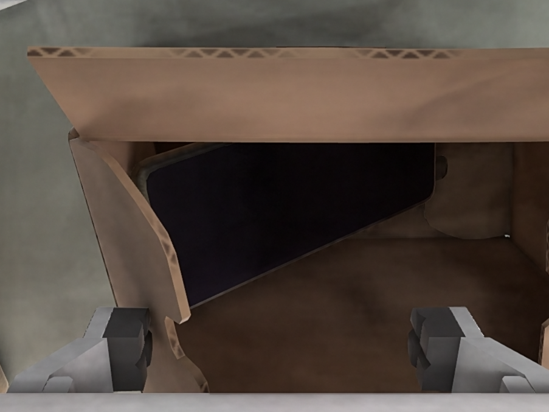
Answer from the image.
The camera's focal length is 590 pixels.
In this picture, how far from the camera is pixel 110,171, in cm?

The depth is 15.2 cm.

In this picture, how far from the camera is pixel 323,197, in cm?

The depth is 29.1 cm.

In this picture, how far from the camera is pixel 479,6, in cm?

The depth is 31.0 cm.

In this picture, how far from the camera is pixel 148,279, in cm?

The depth is 15.9 cm.

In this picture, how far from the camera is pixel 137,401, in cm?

The depth is 11.7 cm.

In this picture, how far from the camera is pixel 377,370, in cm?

The depth is 24.0 cm.

